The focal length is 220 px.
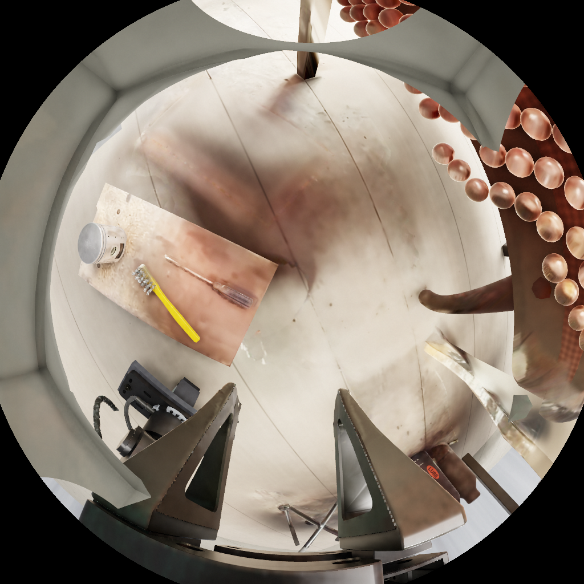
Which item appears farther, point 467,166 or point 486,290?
point 486,290

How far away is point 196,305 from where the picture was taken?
0.269 meters

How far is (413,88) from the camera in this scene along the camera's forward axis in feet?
0.276

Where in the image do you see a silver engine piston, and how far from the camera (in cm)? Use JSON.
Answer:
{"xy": [96, 245], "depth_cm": 18.4}

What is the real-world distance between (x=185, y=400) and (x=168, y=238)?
10.68 inches

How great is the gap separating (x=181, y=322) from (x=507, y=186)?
35.6 cm

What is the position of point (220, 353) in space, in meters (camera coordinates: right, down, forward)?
(-0.100, 0.087, 0.283)

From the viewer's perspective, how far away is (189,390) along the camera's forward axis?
1.132 feet

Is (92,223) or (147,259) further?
(147,259)

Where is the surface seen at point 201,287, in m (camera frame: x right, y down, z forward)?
(-0.119, -0.006, 0.266)

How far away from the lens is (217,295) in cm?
27.0

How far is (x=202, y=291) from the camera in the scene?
267 millimetres

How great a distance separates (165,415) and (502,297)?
445 millimetres

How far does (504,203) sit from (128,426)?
18.31 inches

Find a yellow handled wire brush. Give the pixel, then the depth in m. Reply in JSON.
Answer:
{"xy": [149, 280], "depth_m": 0.250}

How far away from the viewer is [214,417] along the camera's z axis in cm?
6.4

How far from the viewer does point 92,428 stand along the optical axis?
8 mm

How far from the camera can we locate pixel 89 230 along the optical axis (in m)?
0.179

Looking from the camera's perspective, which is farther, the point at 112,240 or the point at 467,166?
the point at 112,240
